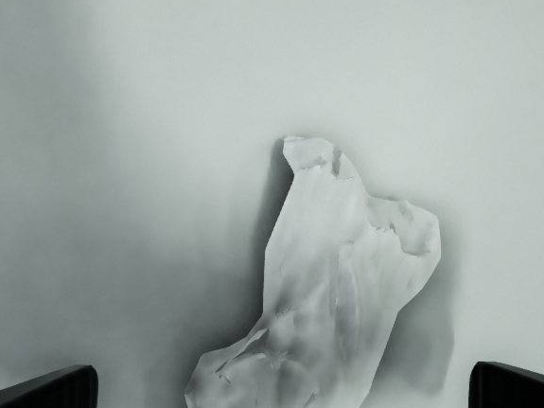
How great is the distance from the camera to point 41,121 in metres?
0.09

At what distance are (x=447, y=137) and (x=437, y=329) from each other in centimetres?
5.7

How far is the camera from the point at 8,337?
0.11m

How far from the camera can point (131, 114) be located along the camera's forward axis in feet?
0.31

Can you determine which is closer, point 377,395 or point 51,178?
point 51,178

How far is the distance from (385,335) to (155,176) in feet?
0.24

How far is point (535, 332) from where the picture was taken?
114mm

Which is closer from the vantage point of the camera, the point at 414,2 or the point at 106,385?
the point at 414,2

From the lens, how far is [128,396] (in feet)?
0.37

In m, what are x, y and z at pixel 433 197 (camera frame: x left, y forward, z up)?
(-0.044, 0.103, 0.002)

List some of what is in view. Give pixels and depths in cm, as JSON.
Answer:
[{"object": "white crumpled tissue", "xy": [328, 366], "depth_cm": 9.2}]

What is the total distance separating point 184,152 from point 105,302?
51 millimetres

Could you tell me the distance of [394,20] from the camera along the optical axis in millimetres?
92

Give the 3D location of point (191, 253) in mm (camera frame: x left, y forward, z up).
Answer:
(23, 103, -14)

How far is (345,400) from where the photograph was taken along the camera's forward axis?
99mm

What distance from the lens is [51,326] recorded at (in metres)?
0.11

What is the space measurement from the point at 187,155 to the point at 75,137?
3.0cm
